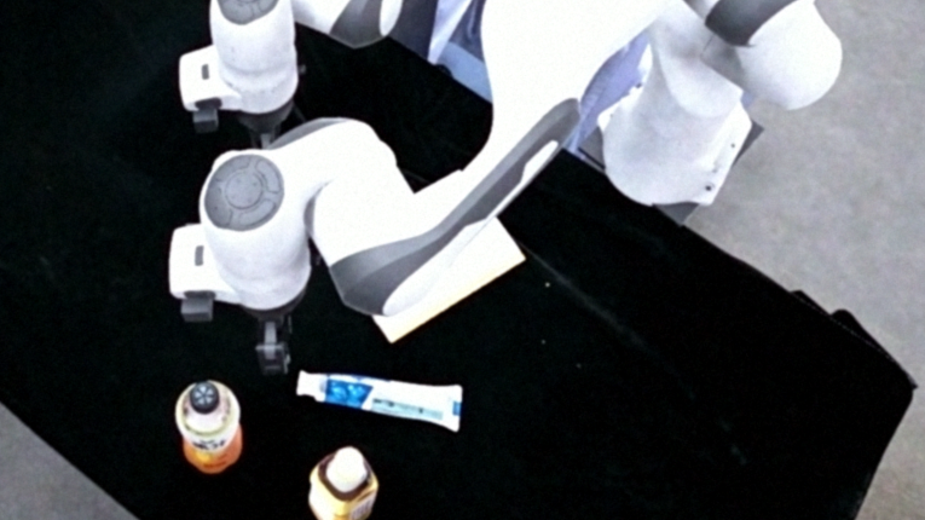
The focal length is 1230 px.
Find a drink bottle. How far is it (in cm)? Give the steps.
Position in the image: (223, 443)
Opposite edges: (180, 430), (239, 425)
Size in pixels = √((239 - 180)² + (430 - 425)²) = 59 px
Real size ≈ 6.5 cm
Depth = focal length × real size / size in pixels = 1230 × 6.5 / 59 = 135.5 cm
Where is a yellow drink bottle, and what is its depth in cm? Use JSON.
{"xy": [329, 491], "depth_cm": 129.5}
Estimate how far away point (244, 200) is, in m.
1.015
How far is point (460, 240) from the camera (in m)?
1.034
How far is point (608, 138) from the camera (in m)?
1.660
